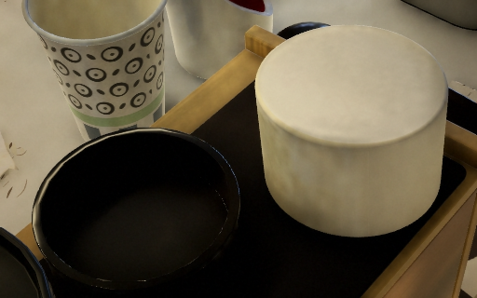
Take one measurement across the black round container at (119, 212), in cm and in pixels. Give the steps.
Actual size ≈ 7.1 cm
Opposite edges: (31, 212), (239, 212)
Apparent size = 239 - 31 = 208 px
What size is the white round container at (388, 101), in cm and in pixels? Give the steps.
Actual size ≈ 7.5 cm
Opposite edges: (351, 25), (351, 236)
Apparent size = 236 - 25 = 211 px
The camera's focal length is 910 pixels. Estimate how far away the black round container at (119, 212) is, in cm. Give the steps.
Distance from the camera = focal length * actual size / apparent size = 910 * 7.1 / 208 = 31.1 cm
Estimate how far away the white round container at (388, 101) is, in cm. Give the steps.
Distance from the camera = focal length * actual size / apparent size = 910 * 7.5 / 211 = 32.3 cm
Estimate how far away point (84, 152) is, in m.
0.33
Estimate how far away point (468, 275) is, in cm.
52.3
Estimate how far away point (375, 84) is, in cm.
30.3
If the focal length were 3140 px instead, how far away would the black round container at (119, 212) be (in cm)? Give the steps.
Distance from the camera = focal length * actual size / apparent size = 3140 * 7.1 / 208 = 107.2 cm
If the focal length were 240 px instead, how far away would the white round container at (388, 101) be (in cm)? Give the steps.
Distance from the camera = focal length * actual size / apparent size = 240 * 7.5 / 211 = 8.5 cm
